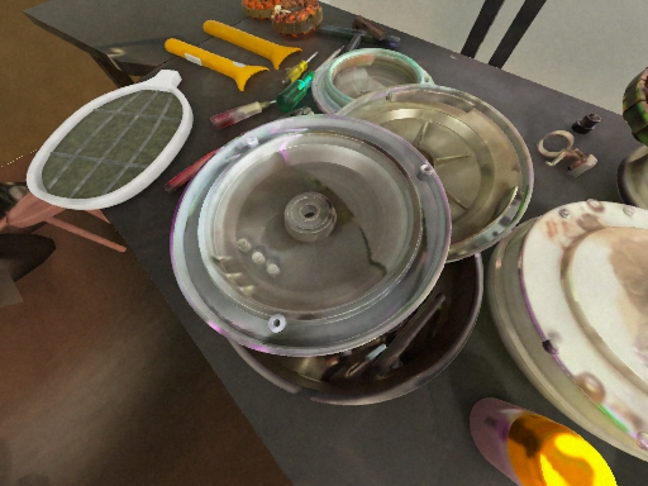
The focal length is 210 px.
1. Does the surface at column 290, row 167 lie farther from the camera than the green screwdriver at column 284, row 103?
No.
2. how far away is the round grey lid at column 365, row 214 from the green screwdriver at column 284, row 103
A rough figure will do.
11 inches.
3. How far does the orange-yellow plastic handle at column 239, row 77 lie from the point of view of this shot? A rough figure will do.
15 inches.
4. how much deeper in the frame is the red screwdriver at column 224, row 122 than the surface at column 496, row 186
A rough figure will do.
6 inches.
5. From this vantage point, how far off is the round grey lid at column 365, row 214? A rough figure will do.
7 inches.
